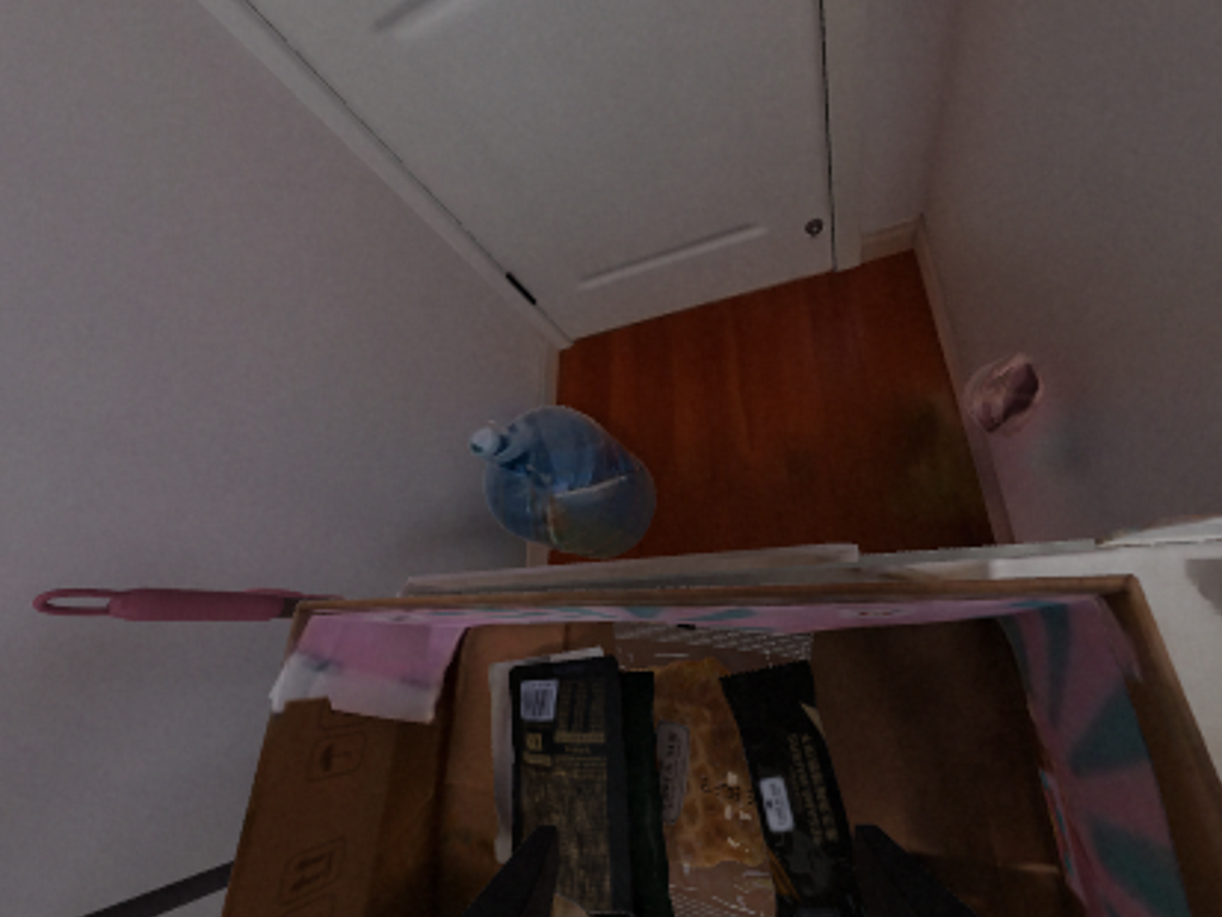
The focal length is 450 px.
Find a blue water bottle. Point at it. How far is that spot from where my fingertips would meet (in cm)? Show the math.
Where the fingertips would meet: at (705, 846), depth ≈ 9.1 cm
Blue water bottle: at (569, 507), depth ≈ 82.0 cm
Forward = object depth - fingertip depth = 82.0 - 9.1 = 72.9 cm
Right of the fingertips ≈ -18.4 cm
Down from the fingertips ≈ -0.9 cm
Straight-line distance = √(forward² + right² + down²) = √(72.9² + (-18.4)² + (-0.9)²) = 75.2 cm
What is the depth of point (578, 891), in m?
0.181
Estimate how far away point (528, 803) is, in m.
0.212
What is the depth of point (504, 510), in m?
0.832
